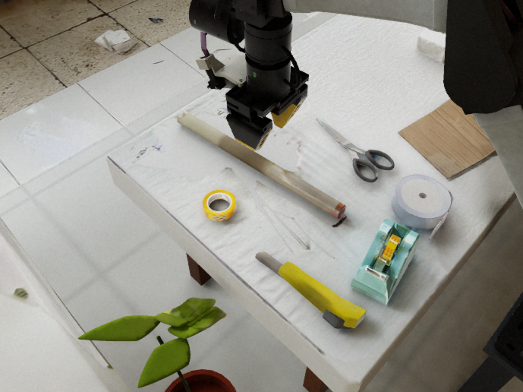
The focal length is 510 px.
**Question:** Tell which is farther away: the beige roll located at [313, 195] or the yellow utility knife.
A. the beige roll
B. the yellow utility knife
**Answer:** A

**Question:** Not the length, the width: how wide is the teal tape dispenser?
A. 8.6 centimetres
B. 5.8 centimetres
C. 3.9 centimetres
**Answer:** B

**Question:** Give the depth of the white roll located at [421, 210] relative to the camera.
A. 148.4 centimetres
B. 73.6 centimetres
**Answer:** B

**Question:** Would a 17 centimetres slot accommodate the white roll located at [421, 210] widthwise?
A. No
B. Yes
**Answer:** B

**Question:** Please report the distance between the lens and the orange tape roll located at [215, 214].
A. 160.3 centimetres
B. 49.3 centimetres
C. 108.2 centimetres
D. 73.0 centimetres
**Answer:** D

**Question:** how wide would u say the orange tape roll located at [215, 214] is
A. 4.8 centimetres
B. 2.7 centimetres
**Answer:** A

